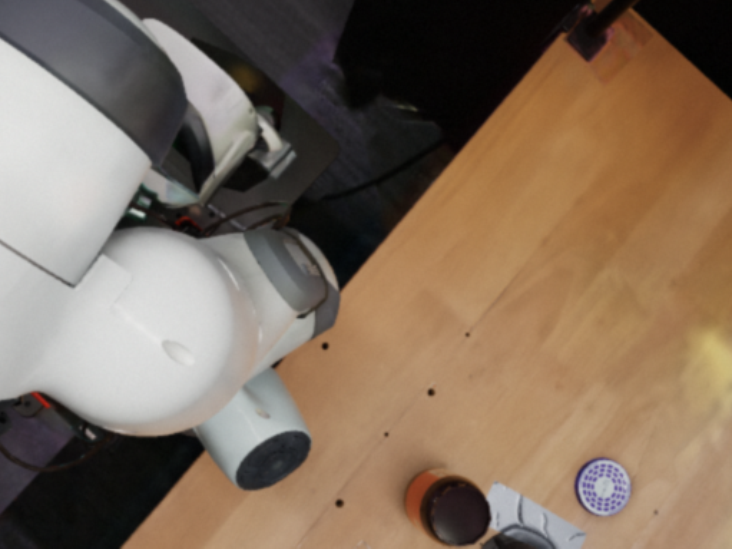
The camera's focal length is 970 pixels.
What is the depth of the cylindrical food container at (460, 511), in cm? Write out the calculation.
True size ≈ 7.0 cm
Edge pixels: (431, 538), (463, 476)
Apparent size = √((463 - 431)² + (538 - 476)²) = 70 px
Depth = focal length · true size / apparent size = 970 · 7.0 / 70 = 97.0 cm
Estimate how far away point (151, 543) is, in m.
1.027
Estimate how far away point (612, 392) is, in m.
1.133
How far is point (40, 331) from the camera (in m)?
0.405
